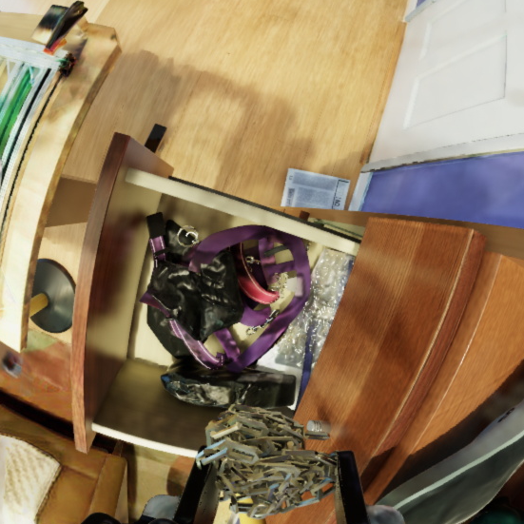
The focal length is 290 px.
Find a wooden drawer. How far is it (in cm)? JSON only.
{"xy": [363, 396], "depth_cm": 18.3}
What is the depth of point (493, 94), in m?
0.61
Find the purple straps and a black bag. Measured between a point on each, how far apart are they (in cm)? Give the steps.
Purple straps: at (209, 358), depth ≈ 38.3 cm
Black bag: at (223, 293), depth ≈ 35.6 cm
Gap in the image plane ≈ 10.1 cm
Depth gap = 38.3 - 35.6 = 2.7 cm
Straight-line distance = √(gap in the image plane² + depth gap²) = √(10.1² + 2.7²) = 10.5 cm
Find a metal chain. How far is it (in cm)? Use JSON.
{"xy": [245, 468], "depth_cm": 8.5}
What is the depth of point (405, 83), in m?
1.08
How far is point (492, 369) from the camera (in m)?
0.15
